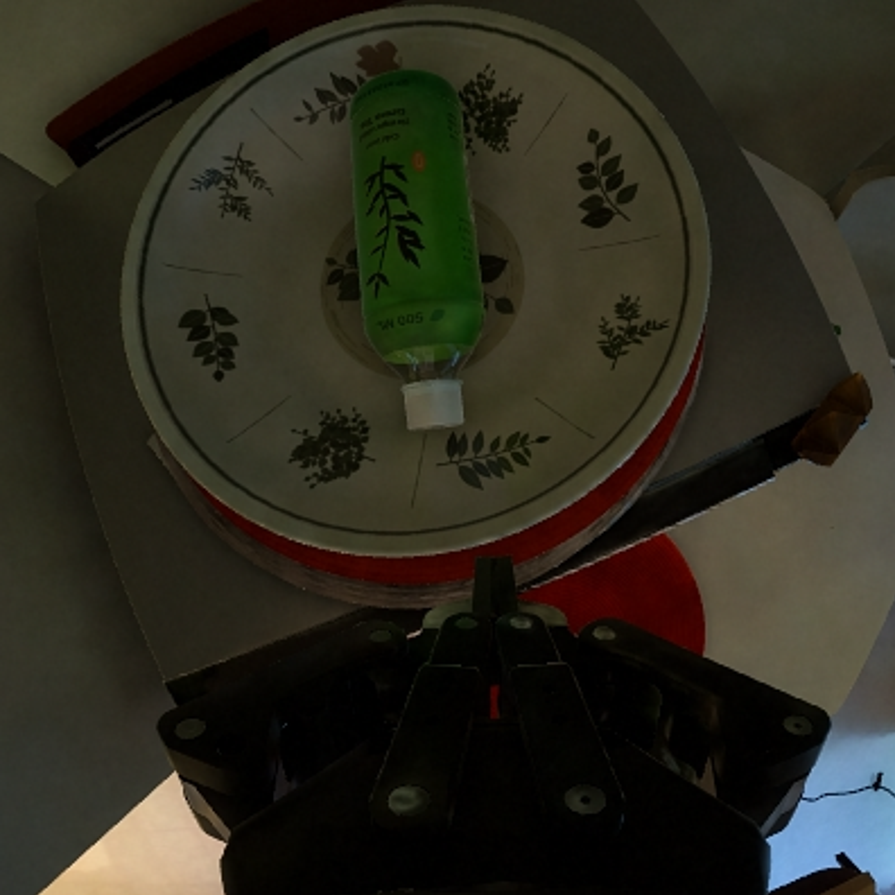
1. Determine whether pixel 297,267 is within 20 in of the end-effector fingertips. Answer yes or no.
Yes
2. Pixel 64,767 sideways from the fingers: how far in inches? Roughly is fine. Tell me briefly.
That's 11 in left.
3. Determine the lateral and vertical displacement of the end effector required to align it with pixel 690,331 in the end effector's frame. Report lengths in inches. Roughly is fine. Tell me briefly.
Roughly 4 in right and 3 in up.
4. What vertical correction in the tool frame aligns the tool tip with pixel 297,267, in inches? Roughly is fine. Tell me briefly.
It's 4 in up.
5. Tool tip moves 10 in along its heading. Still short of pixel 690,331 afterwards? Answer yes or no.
No
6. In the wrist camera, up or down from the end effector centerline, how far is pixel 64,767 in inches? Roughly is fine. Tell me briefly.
A correction of 7 in down.
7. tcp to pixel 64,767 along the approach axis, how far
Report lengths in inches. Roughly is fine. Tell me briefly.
2 in along the approach axis.
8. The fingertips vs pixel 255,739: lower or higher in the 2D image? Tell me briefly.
The fingertips are higher in the 2D image.
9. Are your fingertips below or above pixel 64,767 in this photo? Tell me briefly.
In the photo, the fingertips are above pixel 64,767.
